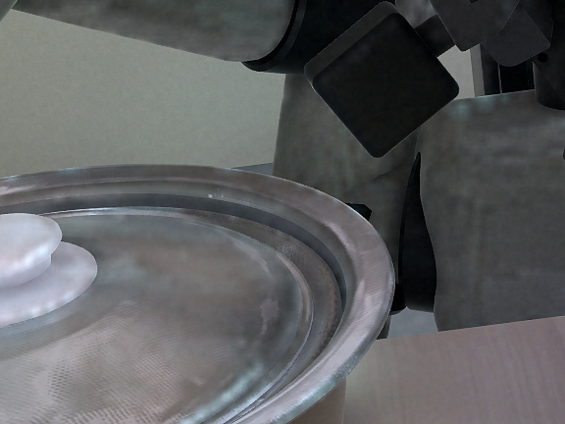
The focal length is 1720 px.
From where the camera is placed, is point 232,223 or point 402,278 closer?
point 232,223

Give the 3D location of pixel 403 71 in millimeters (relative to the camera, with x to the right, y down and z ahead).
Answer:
(44, -51, 627)

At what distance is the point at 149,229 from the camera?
64.7 centimetres

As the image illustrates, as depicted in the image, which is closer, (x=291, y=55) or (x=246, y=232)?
(x=246, y=232)

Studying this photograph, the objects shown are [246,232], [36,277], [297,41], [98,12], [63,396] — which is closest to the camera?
[63,396]

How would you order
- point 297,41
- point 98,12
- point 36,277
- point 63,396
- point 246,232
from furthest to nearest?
1. point 297,41
2. point 98,12
3. point 246,232
4. point 36,277
5. point 63,396

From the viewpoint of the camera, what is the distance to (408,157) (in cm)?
95.6

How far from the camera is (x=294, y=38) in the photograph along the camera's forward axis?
909 mm

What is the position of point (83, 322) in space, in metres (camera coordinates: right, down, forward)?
(-0.066, 0.037, 0.569)

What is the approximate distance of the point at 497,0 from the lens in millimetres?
502

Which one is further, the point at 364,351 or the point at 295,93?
the point at 295,93

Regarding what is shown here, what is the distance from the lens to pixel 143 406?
537 millimetres

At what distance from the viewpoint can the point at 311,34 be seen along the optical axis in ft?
2.989

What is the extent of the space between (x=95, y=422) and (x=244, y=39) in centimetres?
40.3

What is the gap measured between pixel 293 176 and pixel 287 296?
0.352m

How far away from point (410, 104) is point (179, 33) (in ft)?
0.901

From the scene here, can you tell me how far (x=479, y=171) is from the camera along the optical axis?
34.96 inches

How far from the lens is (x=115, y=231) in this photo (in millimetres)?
641

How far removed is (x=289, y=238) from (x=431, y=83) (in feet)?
0.269

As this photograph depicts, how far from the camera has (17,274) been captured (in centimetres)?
58.1

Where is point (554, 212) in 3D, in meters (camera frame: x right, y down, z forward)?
(0.140, 0.000, 0.889)

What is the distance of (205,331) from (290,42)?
1.198ft

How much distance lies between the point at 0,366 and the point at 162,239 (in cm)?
10.1
